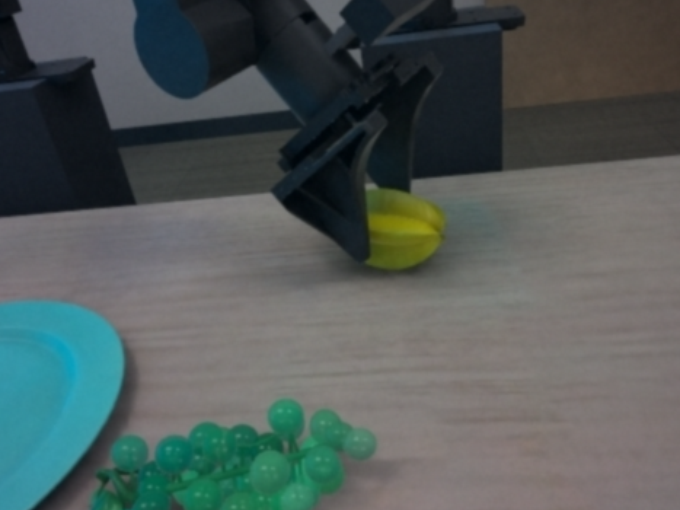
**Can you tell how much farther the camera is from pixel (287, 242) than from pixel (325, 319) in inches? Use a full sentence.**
The range offset of pixel (287, 242) beyond pixel (325, 319) is 4.0 in.

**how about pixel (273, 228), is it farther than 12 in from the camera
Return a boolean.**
true

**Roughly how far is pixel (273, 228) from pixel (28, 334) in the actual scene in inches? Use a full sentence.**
From pixel (273, 228) to pixel (28, 334) it is 8.4 in.

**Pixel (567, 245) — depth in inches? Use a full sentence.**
From the viewpoint of this photo, pixel (567, 245) is 18.0 in away.

